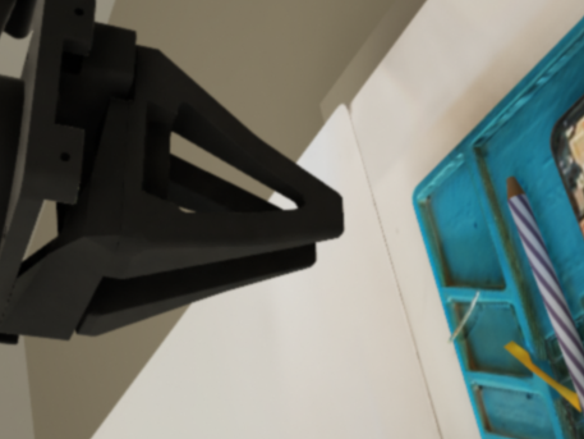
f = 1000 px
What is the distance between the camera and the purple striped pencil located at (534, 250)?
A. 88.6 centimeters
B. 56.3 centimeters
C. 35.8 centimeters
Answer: C
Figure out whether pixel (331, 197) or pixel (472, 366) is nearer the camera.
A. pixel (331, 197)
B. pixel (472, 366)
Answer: A
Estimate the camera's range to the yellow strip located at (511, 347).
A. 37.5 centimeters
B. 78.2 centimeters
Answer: A
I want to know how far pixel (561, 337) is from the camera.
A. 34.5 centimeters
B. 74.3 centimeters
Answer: A
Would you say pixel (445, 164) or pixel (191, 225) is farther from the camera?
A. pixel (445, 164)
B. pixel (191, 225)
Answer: A
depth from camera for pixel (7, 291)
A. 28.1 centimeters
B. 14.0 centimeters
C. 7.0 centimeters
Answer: A
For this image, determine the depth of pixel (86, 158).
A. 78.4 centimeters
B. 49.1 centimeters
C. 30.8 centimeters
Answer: C
